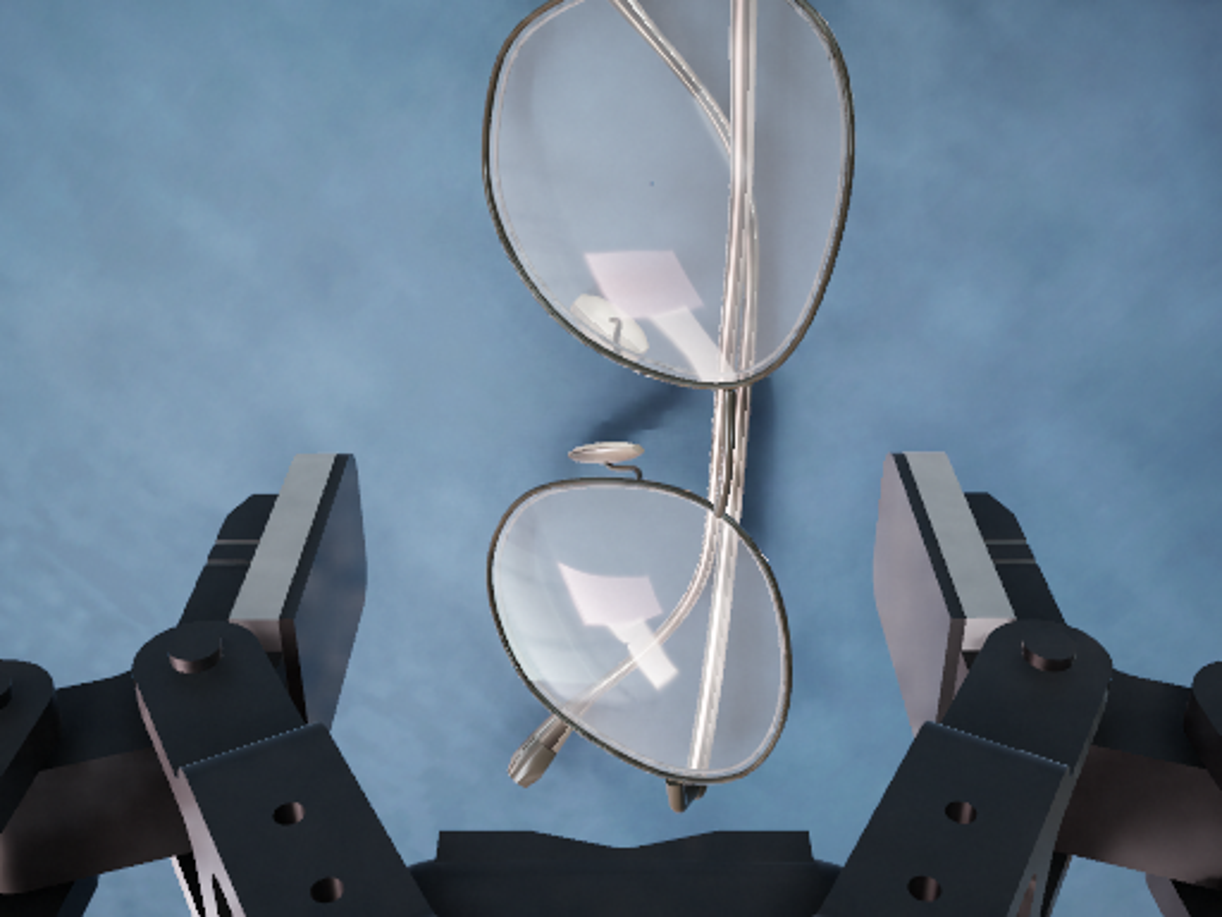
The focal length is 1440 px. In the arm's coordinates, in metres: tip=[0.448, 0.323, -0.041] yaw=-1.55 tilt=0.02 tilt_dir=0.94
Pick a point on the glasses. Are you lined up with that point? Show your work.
Glasses: pixel (583, 249)
Spot straight below the gripper: (622, 399)
Offset right in the image ≈ -0.005 m
Offset up in the image ≈ 0.029 m
Image right, in the arm's axes = (cos(yaw), sin(yaw)) = (cos(-1.55), sin(-1.55)) = (0.021, -1.000)
Image up, in the arm's axes = (-sin(yaw), cos(yaw)) = (1.000, 0.021)
Move = offset right × image right + offset up × image up = -0.005 × (0.021, -1.000) + 0.029 × (1.000, 0.021) = (0.029, 0.006) m
Goal = tip + move = (0.448, 0.323) + (0.029, 0.006) = (0.477, 0.329) m
Length of the move = √(0.029² + 0.006²) = 0.030 m
Lined up (within 0.02 m)? 0.030 ≥ 0.02, so no
